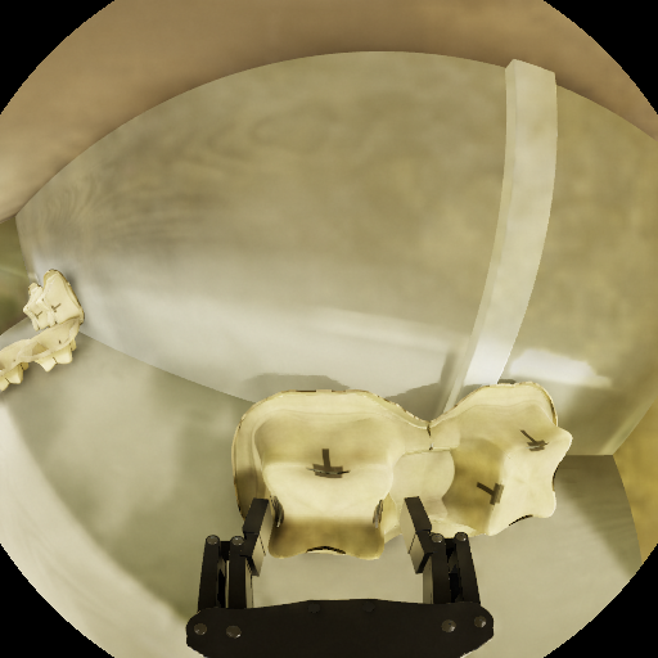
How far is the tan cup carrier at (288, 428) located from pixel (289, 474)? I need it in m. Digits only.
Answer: 0.031
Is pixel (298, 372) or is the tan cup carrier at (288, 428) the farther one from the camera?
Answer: pixel (298, 372)
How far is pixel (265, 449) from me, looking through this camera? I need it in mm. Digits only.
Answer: 119
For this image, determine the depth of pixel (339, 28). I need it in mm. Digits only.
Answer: 70
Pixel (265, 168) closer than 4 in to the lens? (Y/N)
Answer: N
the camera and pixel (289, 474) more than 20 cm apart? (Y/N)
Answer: N
